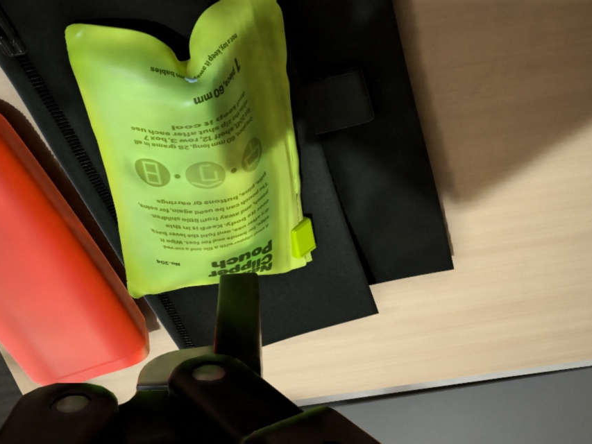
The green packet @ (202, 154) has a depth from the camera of 0.217 m.
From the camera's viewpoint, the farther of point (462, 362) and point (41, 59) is point (462, 362).
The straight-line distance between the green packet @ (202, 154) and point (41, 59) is 0.047 m.
